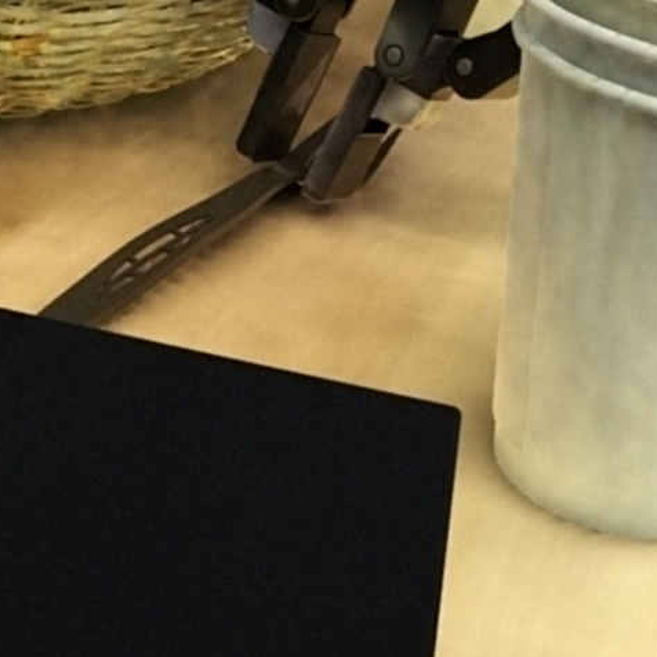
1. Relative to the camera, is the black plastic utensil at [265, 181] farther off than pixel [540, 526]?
Yes.
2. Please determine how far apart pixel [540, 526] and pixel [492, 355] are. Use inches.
2.6 in.
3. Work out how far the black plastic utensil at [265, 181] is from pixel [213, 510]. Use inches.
8.7 in.
